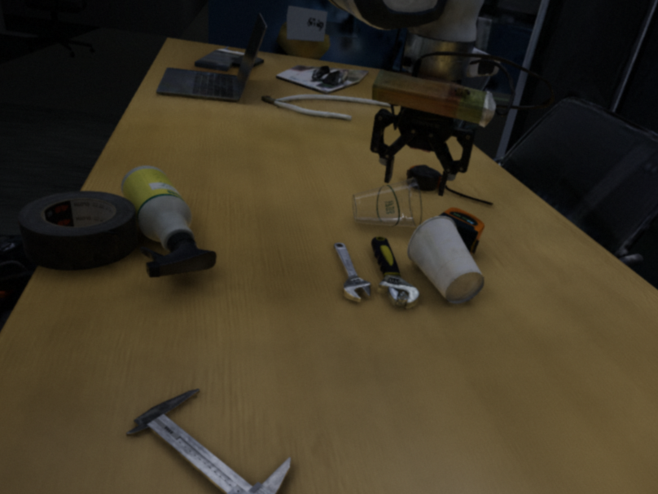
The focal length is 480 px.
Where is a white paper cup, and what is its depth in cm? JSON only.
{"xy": [454, 266], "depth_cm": 65.2}
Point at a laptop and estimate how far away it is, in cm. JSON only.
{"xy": [177, 77], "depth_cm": 144.9}
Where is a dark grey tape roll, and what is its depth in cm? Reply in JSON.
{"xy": [85, 218], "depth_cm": 66.8}
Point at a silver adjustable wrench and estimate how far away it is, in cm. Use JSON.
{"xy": [353, 288], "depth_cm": 64.9}
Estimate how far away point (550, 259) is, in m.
0.851
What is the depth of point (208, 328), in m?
0.548
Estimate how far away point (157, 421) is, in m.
0.427
